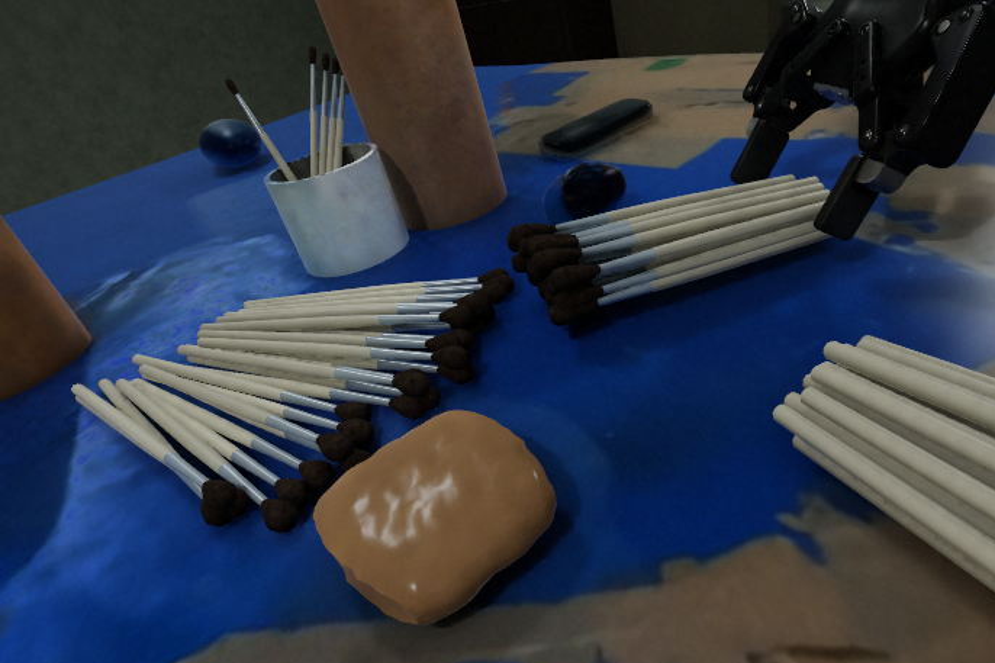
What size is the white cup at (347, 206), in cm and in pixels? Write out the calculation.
Real size ≈ 8.0 cm
Opposite edges: (287, 229), (392, 191)
Apparent size = √((392 - 287)² + (229 - 191)²) = 112 px
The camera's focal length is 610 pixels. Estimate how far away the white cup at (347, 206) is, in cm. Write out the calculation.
Distance from the camera = focal length · real size / apparent size = 610 · 8.0 / 112 = 43.6 cm
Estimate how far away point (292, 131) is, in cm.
101.3
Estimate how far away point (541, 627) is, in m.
0.186
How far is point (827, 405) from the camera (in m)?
0.192
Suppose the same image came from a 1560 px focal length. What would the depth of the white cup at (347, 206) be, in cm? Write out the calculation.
Distance from the camera = focal length · real size / apparent size = 1560 · 8.0 / 112 = 111.4 cm
